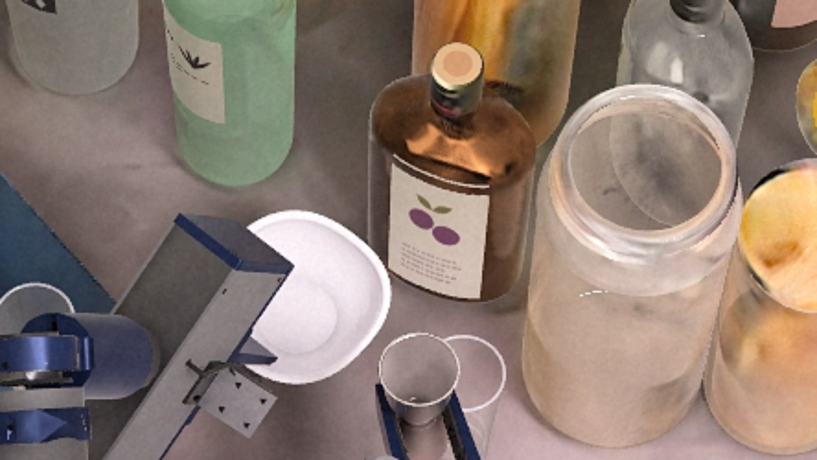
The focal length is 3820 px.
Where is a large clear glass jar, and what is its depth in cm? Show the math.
Location: (611, 186)
Edges: (533, 242), (722, 289)
Apparent span = √((722 − 533)² + (289 − 242)²) = 195 px
Real span ≈ 10.6 cm
Depth = focal length × real span / apparent span = 3820 × 10.6 / 195 = 207.7 cm
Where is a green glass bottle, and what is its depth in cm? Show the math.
Location: (216, 120)
Edges: (172, 92), (293, 92)
Apparent span = 293 − 172 = 121 px
Real span ≈ 7.0 cm
Depth = focal length × real span / apparent span = 3820 × 7.0 / 121 = 221.0 cm
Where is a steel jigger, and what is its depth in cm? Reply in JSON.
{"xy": [413, 370], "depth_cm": 201.9}
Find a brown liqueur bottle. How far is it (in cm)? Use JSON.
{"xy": [471, 227], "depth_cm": 213.9}
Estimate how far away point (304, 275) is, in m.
2.19
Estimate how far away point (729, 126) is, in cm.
214.8
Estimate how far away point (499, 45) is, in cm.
214.4
